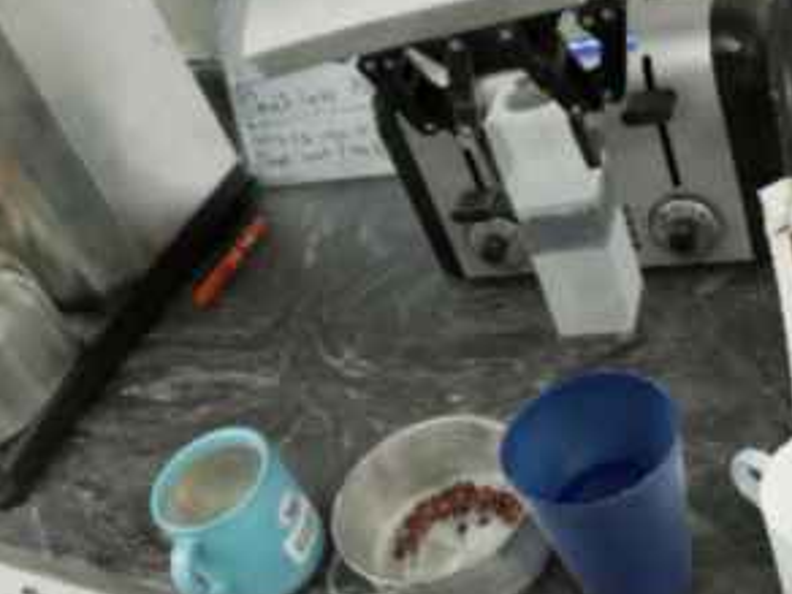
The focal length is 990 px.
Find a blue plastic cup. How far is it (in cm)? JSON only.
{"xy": [606, 519], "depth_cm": 41.9}
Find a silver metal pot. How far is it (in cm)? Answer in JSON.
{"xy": [457, 576], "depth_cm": 49.4}
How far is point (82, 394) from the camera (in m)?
0.828
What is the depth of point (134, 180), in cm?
88.5
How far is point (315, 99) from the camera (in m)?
0.971
